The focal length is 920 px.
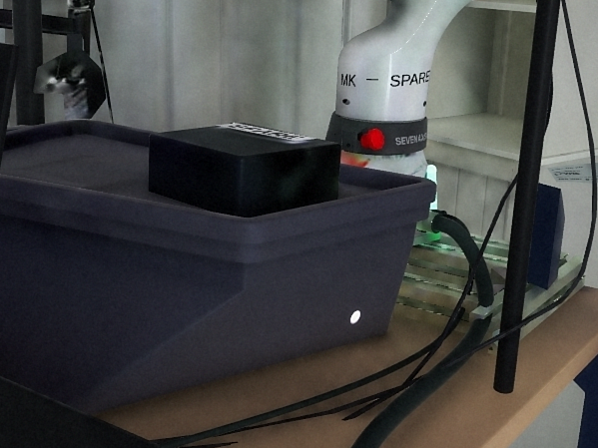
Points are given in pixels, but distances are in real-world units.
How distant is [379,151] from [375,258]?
26.4cm

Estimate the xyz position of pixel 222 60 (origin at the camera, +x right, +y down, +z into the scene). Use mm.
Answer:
(-147, -312, 1742)

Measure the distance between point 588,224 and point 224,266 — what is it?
1.16 metres

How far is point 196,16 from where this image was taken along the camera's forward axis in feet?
5.46

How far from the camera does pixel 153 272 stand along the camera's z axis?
2.477 ft

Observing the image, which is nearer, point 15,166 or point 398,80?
point 15,166

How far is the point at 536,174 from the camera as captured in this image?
30.42 inches

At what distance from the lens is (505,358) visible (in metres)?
0.82

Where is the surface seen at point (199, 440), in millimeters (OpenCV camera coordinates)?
(-76, 164, 695)

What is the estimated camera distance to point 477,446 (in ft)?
2.41

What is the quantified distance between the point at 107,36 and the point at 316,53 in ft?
1.66

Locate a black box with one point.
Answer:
(238, 186)

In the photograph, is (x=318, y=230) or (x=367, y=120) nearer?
(x=318, y=230)

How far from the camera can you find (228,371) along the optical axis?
0.82 metres

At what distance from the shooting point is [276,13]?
180.5 centimetres

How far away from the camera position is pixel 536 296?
966mm

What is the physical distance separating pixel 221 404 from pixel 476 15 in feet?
4.43

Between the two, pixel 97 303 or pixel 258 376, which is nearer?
pixel 97 303
